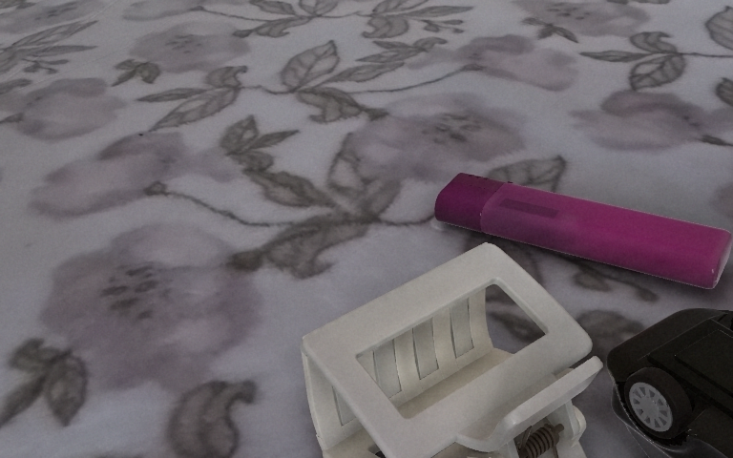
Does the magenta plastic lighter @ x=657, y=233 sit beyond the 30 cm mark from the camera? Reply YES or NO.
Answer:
NO
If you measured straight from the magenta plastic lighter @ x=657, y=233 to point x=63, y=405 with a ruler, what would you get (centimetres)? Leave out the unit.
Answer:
15.9
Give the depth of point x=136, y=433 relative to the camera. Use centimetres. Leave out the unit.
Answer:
18.6
